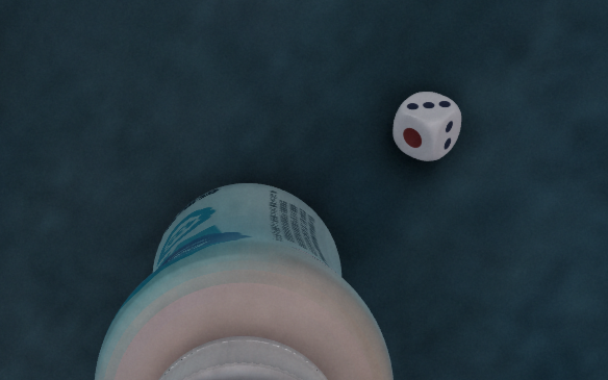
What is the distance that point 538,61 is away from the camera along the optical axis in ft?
1.054

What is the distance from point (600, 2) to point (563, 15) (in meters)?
0.013

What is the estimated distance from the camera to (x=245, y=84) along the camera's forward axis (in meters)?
0.316

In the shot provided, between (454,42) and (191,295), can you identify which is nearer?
(191,295)

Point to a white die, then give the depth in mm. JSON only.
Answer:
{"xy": [435, 124], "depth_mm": 297}

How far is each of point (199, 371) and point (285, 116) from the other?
0.173 meters

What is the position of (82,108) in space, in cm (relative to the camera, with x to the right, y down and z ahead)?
(-7.9, -2.9, 31.4)

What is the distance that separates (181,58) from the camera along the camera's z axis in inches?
12.36

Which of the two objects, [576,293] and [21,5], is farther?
[576,293]

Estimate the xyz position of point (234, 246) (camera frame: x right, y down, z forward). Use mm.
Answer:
(-15, 12, 194)

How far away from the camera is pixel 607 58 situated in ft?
1.058

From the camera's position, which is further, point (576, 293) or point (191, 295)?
point (576, 293)

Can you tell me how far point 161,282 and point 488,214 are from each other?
0.561 ft

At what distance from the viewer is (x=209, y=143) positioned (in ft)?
1.044

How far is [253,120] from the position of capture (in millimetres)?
318

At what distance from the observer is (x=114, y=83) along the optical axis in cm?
31.4

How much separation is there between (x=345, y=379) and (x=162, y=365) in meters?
0.037

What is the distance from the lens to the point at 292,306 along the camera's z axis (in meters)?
0.182
